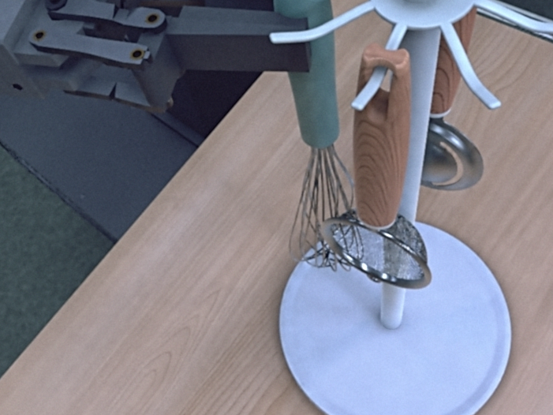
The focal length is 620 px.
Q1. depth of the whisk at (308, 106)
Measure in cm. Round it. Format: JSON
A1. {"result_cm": 30}

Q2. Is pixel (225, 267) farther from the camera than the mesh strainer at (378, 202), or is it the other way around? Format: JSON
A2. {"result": "pixel (225, 267)"}

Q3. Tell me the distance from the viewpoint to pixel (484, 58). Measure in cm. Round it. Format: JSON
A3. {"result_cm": 72}

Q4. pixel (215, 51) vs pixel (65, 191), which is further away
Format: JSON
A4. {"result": "pixel (65, 191)"}

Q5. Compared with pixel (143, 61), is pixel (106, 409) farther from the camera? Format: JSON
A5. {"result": true}

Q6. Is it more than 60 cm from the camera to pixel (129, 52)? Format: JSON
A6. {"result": false}

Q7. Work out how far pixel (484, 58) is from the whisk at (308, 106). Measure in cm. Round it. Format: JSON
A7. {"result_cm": 48}

